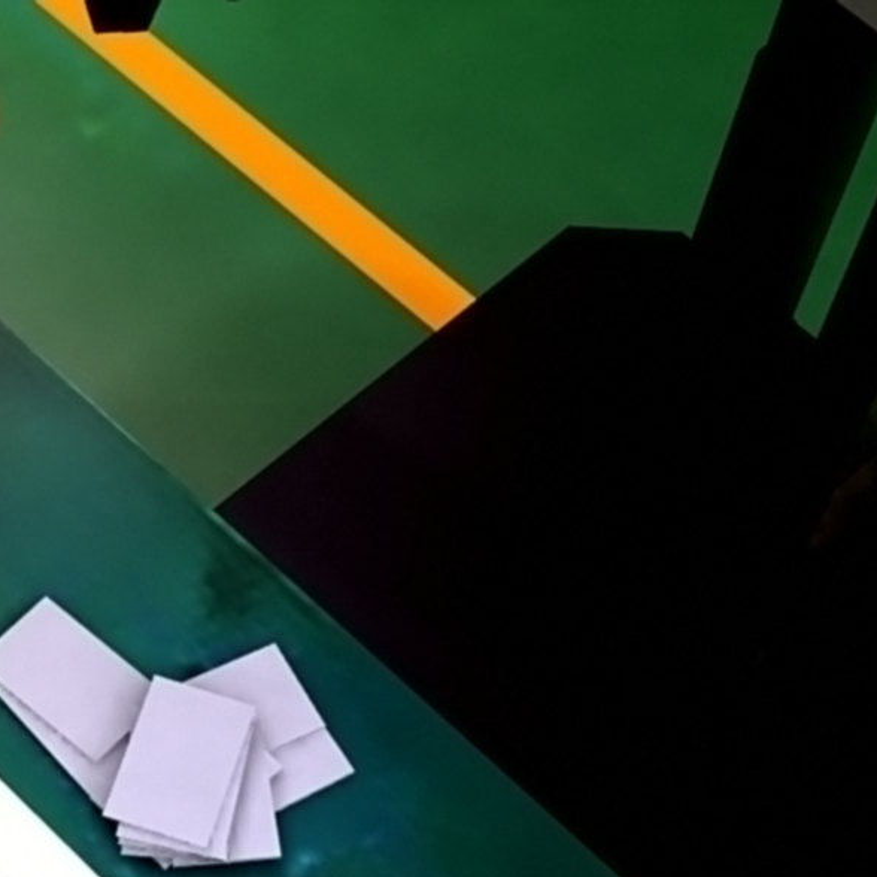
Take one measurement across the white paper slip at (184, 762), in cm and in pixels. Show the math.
Real span ≈ 5.3 cm
Edge pixels: (129, 743), (230, 779)
Apparent span = sqrt((230 - 129)^2 + (779 - 743)^2) = 107 px
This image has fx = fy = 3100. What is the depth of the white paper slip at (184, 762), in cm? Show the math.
Depth = focal length * real span / apparent span = 3100 * 5.3 / 107 = 153.6 cm
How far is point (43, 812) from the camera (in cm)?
154.0
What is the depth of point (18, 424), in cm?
165.9
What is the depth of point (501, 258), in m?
2.648
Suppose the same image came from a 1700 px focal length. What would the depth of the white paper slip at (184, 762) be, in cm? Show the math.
Depth = focal length * real span / apparent span = 1700 * 5.3 / 107 = 84.2 cm
